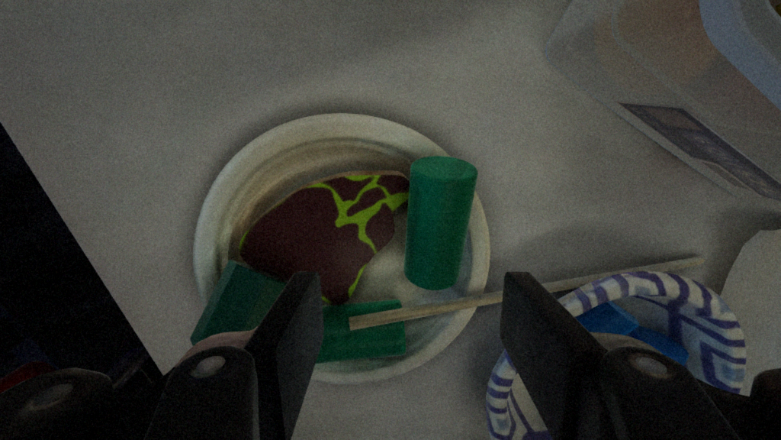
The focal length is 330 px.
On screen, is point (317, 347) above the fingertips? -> no
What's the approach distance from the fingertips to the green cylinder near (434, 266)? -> 2.2 inches
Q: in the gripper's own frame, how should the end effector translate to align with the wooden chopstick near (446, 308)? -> 0.9 inches right and 1.6 inches down
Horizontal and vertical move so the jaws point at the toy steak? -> 1.6 inches left and 0.3 inches up
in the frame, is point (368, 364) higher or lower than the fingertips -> lower
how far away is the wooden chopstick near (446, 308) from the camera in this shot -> 6.9 inches
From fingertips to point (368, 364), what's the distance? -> 4.5 inches
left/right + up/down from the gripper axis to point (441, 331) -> 0.9 inches right and 2.4 inches down
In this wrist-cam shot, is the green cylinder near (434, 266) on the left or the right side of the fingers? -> right
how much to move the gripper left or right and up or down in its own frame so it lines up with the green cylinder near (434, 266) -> 0.6 inches right and 0.5 inches down
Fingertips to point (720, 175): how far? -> 7.1 inches
